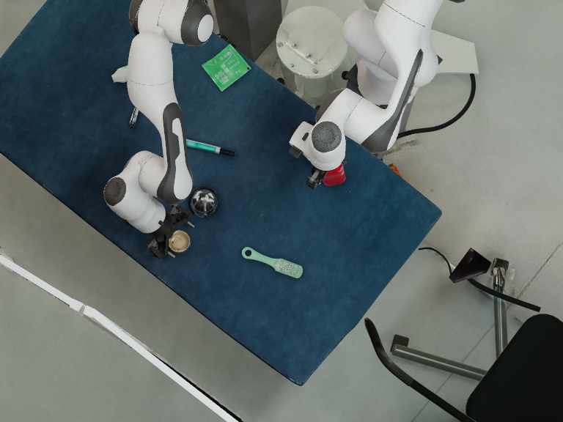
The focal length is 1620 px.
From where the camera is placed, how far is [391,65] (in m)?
3.952

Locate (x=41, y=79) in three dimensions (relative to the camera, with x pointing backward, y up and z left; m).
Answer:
(-4.340, 0.353, 0.644)

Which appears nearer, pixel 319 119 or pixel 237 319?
pixel 319 119

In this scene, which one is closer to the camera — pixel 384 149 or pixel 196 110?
pixel 384 149

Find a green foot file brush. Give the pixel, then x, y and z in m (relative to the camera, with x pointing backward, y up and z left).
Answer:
[280,267], at (-4.246, -0.149, 0.003)

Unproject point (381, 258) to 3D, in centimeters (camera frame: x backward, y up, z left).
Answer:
(-425.4, -12.4, -26.3)

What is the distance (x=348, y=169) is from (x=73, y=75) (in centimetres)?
78.0

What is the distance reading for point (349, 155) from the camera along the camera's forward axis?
169.16 inches

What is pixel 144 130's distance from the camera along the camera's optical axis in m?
4.315

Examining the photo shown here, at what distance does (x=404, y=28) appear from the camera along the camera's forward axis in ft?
11.888

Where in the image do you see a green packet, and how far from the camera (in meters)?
(229, 66), 4.331 meters

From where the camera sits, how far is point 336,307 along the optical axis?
4236 millimetres

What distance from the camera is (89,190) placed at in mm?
4292

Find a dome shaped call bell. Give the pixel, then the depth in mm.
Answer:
(210, 201), 4249 mm

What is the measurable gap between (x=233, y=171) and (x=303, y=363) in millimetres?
541

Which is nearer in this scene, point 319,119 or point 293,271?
point 319,119

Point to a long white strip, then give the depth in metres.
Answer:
[102, 321], 3.226 metres

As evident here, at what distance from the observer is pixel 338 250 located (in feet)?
13.971

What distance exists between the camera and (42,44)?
4.355 metres

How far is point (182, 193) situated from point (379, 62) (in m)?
0.581

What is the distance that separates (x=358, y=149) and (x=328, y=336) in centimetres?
50.5
